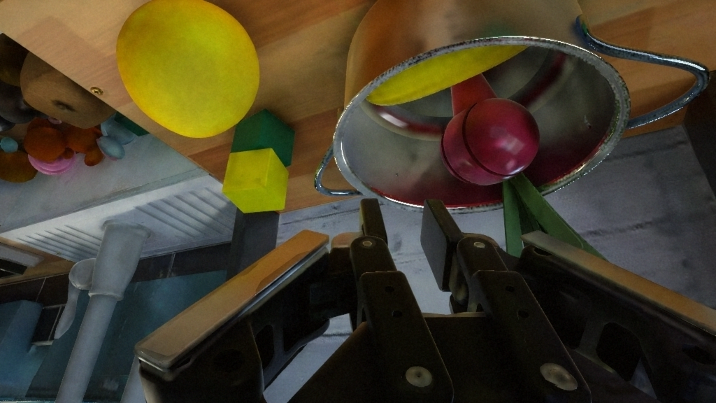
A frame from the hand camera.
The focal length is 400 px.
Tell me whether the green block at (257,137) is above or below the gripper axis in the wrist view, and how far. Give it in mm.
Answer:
12 up
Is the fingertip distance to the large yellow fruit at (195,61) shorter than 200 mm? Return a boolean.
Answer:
true
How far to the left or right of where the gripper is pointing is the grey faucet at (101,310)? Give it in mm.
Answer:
257 to the left
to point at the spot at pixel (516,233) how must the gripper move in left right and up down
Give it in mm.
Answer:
70 to the right / 28 down
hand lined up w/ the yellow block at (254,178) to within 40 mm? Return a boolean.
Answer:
false
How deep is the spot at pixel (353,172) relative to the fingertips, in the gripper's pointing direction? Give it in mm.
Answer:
46
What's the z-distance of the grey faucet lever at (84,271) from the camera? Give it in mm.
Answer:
407
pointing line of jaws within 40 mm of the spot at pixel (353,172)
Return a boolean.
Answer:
true
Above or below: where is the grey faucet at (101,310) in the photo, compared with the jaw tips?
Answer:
below
